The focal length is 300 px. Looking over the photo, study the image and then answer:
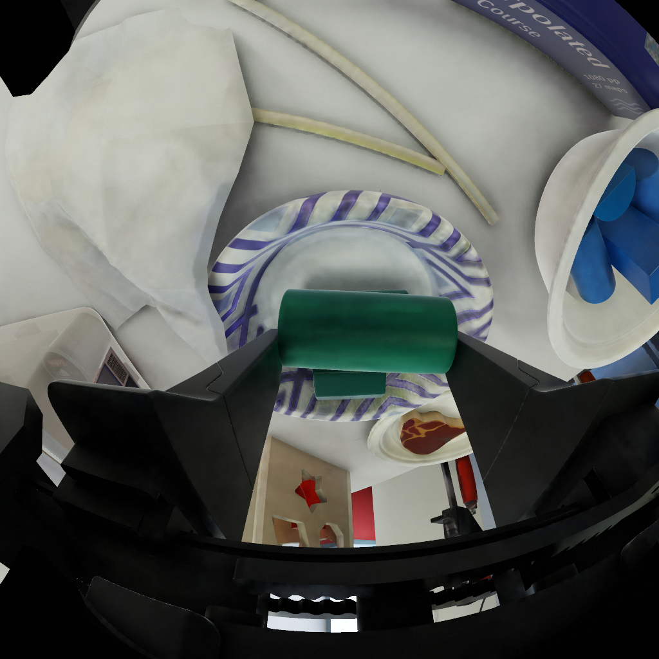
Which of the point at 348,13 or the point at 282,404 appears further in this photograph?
the point at 282,404

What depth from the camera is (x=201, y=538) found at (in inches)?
1.56

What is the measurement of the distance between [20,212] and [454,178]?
0.272 meters

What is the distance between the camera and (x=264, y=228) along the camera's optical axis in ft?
0.346

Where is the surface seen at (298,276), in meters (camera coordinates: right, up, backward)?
(-0.017, 0.029, -0.161)

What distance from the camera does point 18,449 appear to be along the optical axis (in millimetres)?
24

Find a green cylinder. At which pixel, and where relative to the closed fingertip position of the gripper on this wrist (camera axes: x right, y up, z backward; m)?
[385, 340], offset (0.007, 0.001, 0.017)

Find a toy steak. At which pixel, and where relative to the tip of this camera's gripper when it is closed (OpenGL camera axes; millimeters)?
(434, 432), offset (88, -92, -147)

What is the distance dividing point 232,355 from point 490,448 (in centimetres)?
8.0

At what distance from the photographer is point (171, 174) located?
0.308ft

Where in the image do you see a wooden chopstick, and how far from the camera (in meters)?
(287,25), 0.075 meters

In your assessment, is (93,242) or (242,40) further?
(93,242)

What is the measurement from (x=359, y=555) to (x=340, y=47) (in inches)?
6.33

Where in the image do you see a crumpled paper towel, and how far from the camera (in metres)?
(147,80), 0.079 metres

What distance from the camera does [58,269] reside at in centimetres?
14.9

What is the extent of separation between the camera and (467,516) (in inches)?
11.41

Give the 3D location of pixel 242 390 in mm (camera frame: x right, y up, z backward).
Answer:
(-21, -15, -71)

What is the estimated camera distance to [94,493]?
0.125ft

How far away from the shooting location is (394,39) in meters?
0.082

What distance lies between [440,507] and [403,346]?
61.33 inches
